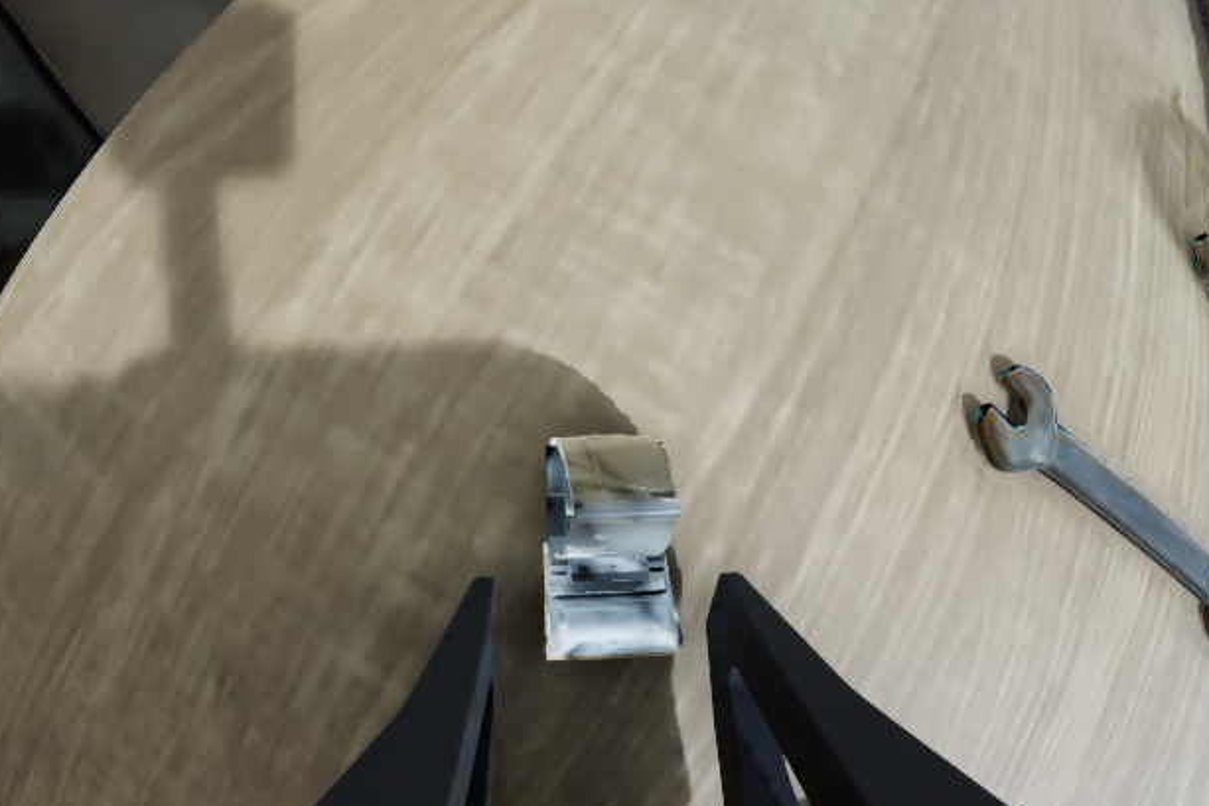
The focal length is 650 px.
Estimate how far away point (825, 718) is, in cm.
6.0
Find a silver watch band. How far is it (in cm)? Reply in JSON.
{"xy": [622, 531], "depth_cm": 8.5}
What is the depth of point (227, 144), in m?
0.13
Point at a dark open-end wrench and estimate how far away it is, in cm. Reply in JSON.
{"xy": [1133, 517], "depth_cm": 11.0}
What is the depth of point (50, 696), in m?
0.11
